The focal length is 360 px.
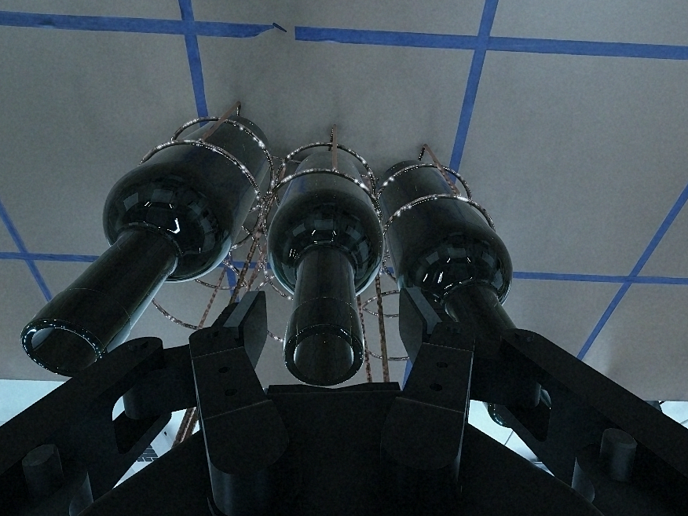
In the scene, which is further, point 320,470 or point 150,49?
point 150,49

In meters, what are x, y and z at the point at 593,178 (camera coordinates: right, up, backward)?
(0.250, 0.080, -0.363)

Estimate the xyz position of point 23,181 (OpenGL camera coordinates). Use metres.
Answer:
(-0.328, 0.079, -0.363)

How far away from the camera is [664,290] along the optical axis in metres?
0.451

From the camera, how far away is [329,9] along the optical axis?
10.93 inches

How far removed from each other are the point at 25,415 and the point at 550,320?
530 millimetres

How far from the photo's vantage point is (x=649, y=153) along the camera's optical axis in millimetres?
348

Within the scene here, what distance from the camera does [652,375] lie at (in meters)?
0.549

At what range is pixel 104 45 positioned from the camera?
292 millimetres

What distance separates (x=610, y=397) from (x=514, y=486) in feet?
0.121

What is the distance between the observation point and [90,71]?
11.95 inches

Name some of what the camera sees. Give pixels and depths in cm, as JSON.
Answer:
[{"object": "copper wire wine basket", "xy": [272, 193], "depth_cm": 24.5}, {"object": "black wine bottle", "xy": [318, 264], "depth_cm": 16.7}]

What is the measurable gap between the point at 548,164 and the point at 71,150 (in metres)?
0.466

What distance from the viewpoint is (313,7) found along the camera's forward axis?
0.277 metres

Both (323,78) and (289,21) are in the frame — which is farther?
(323,78)

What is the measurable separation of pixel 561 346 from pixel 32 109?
0.669m

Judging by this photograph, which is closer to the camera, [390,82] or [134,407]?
[134,407]

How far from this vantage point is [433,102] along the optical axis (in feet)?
1.048
